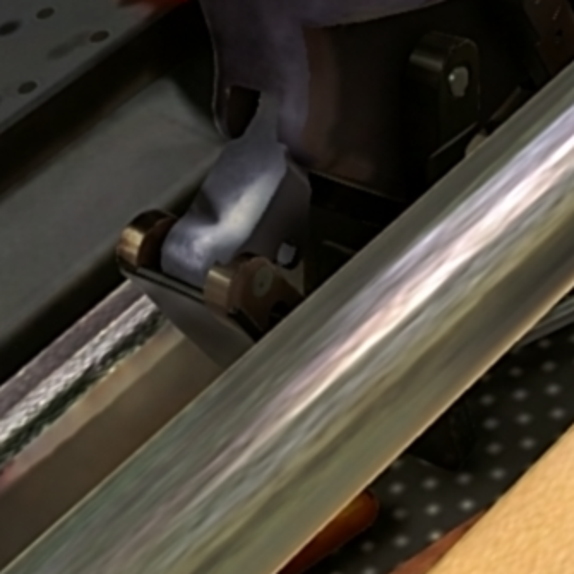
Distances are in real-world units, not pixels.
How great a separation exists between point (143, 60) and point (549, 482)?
0.906 ft

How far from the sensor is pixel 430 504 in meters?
0.334

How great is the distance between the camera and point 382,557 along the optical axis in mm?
327

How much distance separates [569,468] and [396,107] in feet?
0.356

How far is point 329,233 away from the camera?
0.298 meters

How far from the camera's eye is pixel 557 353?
355mm

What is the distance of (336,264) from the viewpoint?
30.9cm

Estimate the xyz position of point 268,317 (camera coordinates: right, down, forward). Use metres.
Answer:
(-0.003, 0.005, 0.257)

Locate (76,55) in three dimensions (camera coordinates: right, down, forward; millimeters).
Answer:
(-56, -62, 424)

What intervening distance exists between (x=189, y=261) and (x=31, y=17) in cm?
21.2

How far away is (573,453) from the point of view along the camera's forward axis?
176 millimetres

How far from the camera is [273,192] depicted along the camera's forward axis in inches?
9.99

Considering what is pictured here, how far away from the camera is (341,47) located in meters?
0.253

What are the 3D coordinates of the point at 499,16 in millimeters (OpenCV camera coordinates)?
(37, -47, 285)

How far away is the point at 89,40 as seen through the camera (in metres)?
0.428
